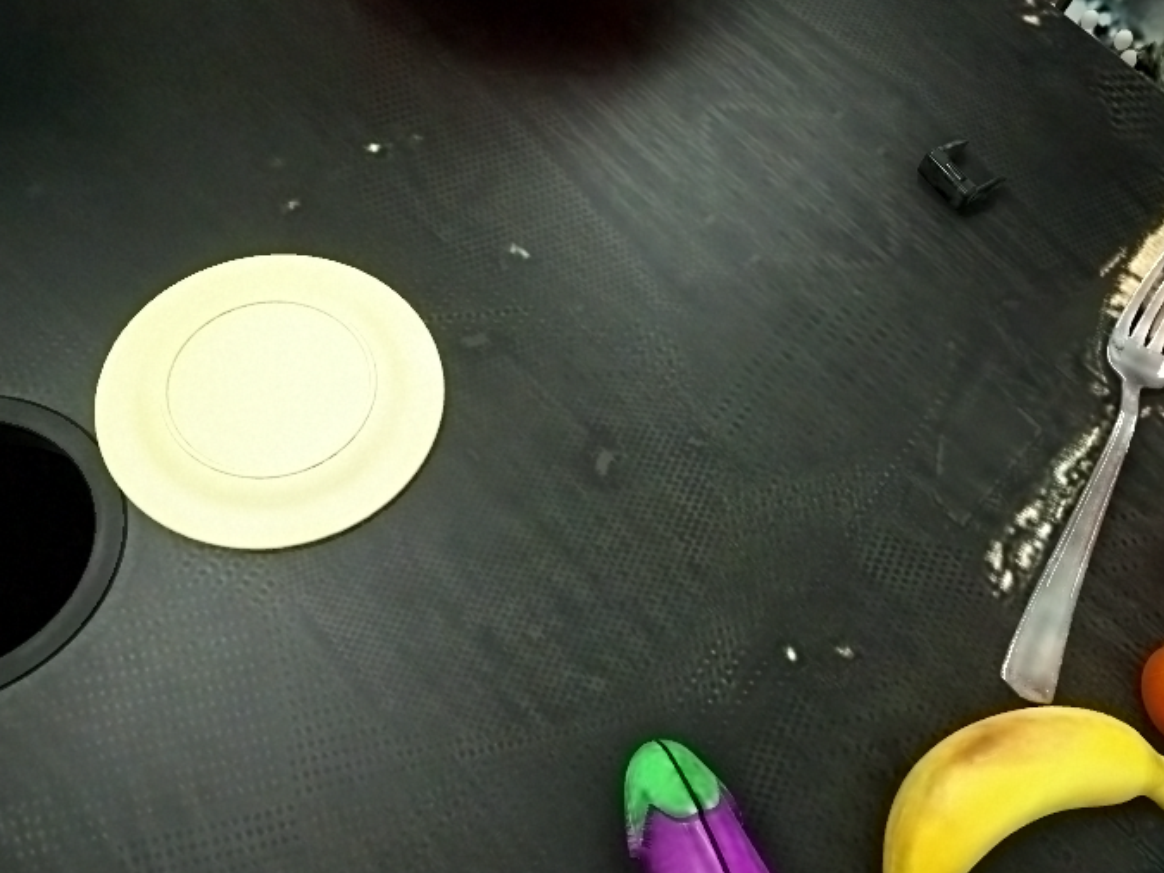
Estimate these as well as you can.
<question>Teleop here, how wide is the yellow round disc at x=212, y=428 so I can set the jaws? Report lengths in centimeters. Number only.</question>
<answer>9.6</answer>
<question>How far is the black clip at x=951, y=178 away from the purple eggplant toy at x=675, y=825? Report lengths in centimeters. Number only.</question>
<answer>24.4</answer>
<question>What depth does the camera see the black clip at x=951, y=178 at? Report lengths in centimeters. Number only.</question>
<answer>32.6</answer>
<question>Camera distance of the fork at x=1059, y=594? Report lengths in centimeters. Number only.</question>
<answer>28.2</answer>
